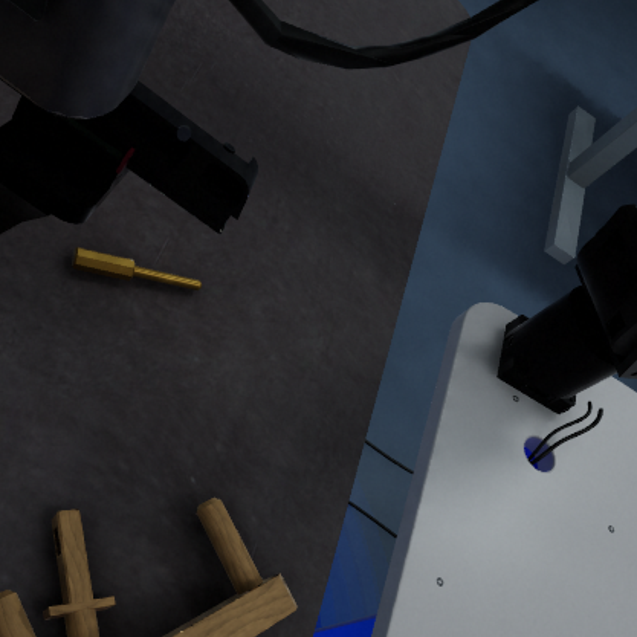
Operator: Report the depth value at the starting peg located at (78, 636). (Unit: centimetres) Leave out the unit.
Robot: 27.4
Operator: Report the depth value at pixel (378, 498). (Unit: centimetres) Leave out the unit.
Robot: 137.3
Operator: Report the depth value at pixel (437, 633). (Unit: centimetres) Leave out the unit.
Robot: 39.0
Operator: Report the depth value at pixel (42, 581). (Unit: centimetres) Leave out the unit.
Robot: 28.9
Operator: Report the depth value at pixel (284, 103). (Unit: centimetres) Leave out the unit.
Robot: 54.8
